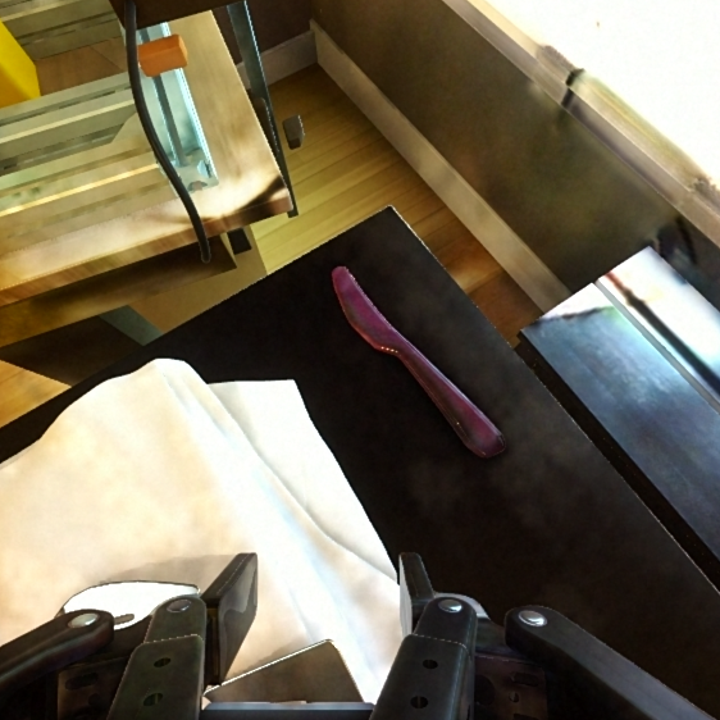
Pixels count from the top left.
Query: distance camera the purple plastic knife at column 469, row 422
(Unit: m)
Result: Approximately 0.258 m.
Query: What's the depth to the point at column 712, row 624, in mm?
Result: Approximately 224 mm.
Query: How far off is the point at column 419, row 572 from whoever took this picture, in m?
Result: Approximately 0.116 m.
